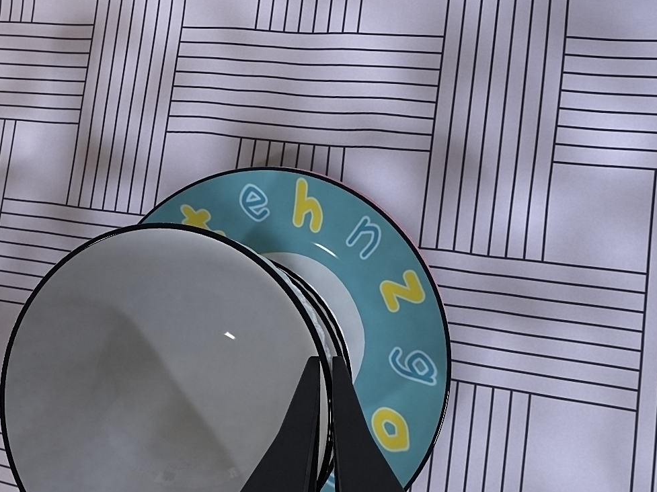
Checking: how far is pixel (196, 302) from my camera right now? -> 168mm
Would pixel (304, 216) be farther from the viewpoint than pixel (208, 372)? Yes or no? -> yes
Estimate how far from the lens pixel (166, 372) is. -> 171mm
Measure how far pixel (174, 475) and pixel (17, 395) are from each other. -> 66mm
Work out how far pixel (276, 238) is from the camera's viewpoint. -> 225mm
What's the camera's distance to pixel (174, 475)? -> 156mm
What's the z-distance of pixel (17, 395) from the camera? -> 136mm
